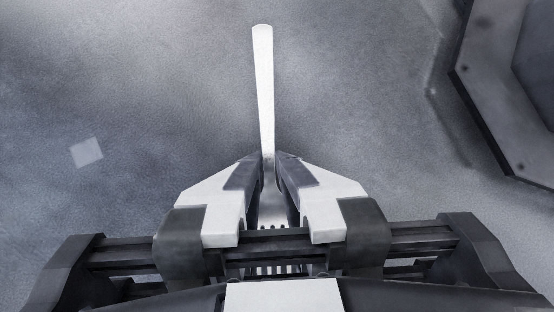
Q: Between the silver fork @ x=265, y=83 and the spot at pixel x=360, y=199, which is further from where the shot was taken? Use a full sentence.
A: Of the spot at pixel x=360, y=199 and the silver fork @ x=265, y=83, the camera is farther from the silver fork @ x=265, y=83.
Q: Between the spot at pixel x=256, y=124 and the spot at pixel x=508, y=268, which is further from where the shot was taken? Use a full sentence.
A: Of the spot at pixel x=508, y=268 and the spot at pixel x=256, y=124, the camera is farther from the spot at pixel x=256, y=124.
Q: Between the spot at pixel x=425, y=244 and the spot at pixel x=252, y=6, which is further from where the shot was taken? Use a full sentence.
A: Of the spot at pixel x=252, y=6 and the spot at pixel x=425, y=244, the camera is farther from the spot at pixel x=252, y=6.
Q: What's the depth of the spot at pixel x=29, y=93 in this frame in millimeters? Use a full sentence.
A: As far as I can tell, the spot at pixel x=29, y=93 is 194 millimeters from the camera.
